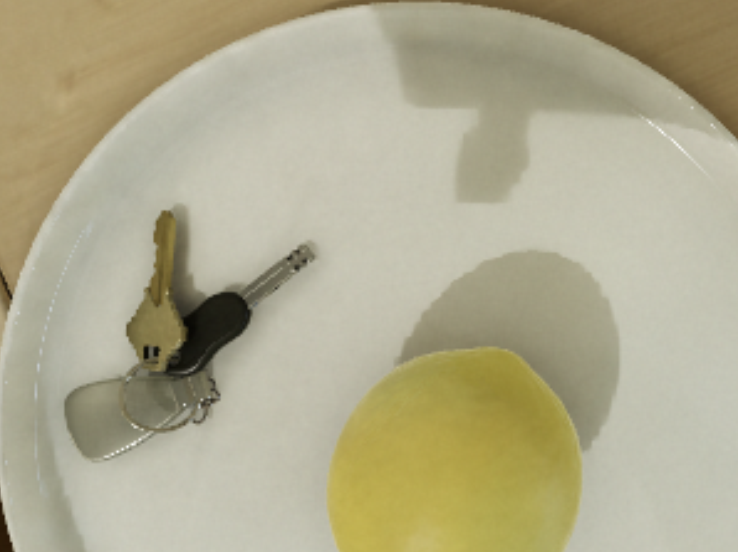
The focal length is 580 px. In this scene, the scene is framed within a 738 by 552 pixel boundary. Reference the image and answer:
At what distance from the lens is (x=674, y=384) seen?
0.588 ft

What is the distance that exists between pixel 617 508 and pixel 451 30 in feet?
0.542

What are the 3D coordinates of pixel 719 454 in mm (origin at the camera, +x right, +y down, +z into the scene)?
(116, 59, 176)

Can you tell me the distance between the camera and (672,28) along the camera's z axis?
0.191 metres

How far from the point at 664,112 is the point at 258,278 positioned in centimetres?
14.2

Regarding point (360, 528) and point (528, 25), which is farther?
point (528, 25)

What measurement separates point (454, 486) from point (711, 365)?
10.6 centimetres

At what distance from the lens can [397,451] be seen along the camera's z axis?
13.8 cm

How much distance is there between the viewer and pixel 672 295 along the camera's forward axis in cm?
18.1

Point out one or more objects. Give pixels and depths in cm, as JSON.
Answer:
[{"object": "keys", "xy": [117, 412], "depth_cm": 20.5}, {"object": "yellow lemon", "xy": [499, 466], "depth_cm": 13.2}]

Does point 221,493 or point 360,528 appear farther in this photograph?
point 221,493

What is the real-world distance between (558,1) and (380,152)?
0.080 metres

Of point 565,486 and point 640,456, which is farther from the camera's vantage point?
point 640,456

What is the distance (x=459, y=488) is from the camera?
0.130 metres

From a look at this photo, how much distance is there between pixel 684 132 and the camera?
17.7 cm

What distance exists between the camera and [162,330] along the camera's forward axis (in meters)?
0.199

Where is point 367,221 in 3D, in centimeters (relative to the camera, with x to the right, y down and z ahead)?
(0.1, -1.8, 19.8)

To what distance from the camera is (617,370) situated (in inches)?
7.18
